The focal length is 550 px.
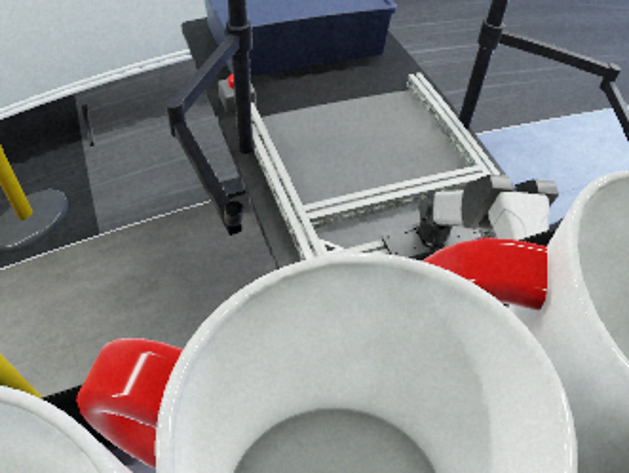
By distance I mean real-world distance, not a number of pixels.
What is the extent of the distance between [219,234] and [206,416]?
205.2 centimetres

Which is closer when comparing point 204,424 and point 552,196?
point 204,424

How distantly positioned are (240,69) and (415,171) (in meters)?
0.461

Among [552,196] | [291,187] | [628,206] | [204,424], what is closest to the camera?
[204,424]

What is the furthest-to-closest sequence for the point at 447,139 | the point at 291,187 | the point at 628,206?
the point at 447,139, the point at 291,187, the point at 628,206

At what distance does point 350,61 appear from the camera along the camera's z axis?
151.6 centimetres

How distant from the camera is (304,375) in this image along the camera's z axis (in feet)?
0.521

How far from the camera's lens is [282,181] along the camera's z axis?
1175 millimetres

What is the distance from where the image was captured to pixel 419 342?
0.138m

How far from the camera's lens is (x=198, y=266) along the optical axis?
6.699 ft

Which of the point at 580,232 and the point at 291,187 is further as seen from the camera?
the point at 291,187

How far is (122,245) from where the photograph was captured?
208.8 centimetres

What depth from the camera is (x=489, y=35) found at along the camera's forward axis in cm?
112.4

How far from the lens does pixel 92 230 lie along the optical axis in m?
2.130

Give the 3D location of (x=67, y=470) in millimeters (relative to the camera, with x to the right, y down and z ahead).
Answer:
(-73, 67, 139)

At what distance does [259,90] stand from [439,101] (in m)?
0.469

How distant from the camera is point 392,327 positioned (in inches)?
5.38

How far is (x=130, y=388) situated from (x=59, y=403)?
0.096m

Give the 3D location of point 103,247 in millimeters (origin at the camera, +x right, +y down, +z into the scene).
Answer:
(-843, 32, 2079)

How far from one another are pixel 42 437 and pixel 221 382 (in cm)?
4.6

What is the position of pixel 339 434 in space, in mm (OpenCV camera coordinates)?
(9, 69, 182)

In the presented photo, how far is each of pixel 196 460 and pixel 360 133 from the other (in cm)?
125.3
